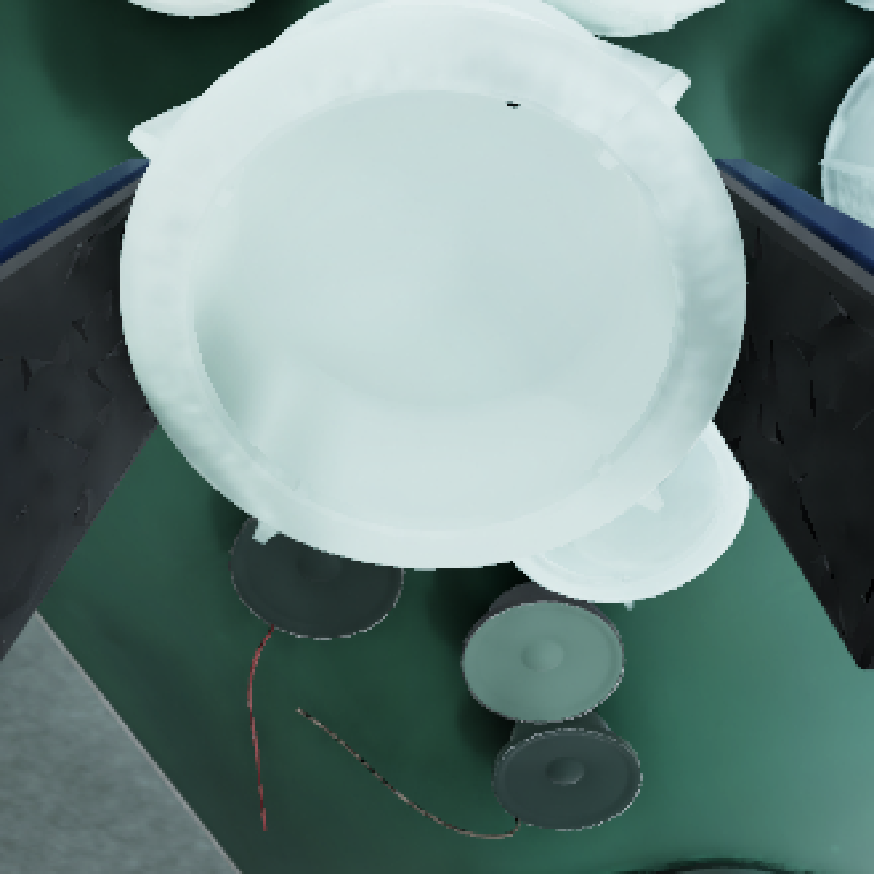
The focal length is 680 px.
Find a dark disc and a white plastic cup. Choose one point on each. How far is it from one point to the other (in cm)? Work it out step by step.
Dark disc: at (537, 766), depth ≈ 23.5 cm
White plastic cup: at (357, 301), depth ≈ 10.2 cm
Gap in the image plane ≈ 16.0 cm
Depth gap = 23.5 − 10.2 = 13.3 cm
Total distance = √(gap in the image plane² + depth gap²) = √(16.0² + 13.3²) = 20.8 cm
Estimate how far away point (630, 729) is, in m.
0.252
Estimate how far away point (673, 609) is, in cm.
23.0
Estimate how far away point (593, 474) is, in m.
0.078
